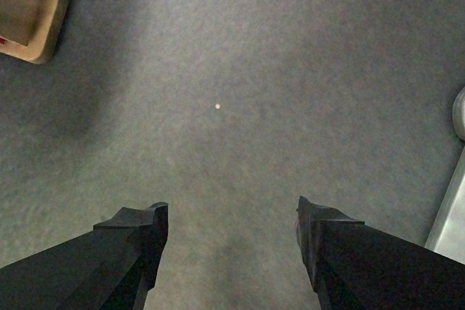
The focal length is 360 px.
1. Along the approach axis only, how far from the fingertips to pixel x=2, y=213? Give it in cm.
5.4 centimeters
2. How big is the gap between the gripper tips and pixel x=239, y=22? Give it in cm.
10.5 centimeters
3. What direction, left or right, puts the gripper in line with pixel x=443, y=114?
Right
4. How far laterally do the gripper fingers have to travel to be aligned with pixel x=2, y=213? Give it in cm.
Left 12.8 centimeters
5. In the tool frame, what's the up-or-down component of the offset to pixel x=2, y=213 from the tool axis? Give it in cm.
Down 4.2 centimeters
